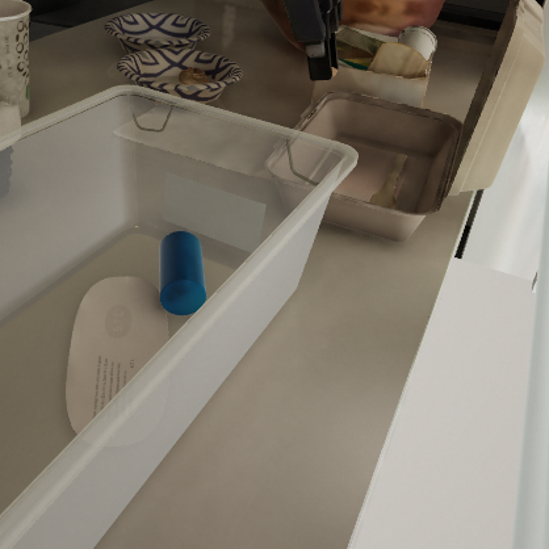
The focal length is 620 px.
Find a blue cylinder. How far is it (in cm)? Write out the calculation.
Position in the image: (180, 284)
Edges: (158, 273), (203, 273)
Span in pixels = 203 - 158 = 45 px
Real span ≈ 3.1 cm
Distance from the camera = focal length * real span / span in pixels = 620 * 3.1 / 45 = 42.7 cm
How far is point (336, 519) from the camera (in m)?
0.32
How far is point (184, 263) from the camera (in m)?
0.43
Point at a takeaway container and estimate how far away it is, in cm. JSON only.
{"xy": [374, 121], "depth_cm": 70.1}
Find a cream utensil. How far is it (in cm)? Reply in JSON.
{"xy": [376, 198], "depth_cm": 59.0}
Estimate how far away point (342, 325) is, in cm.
44.3
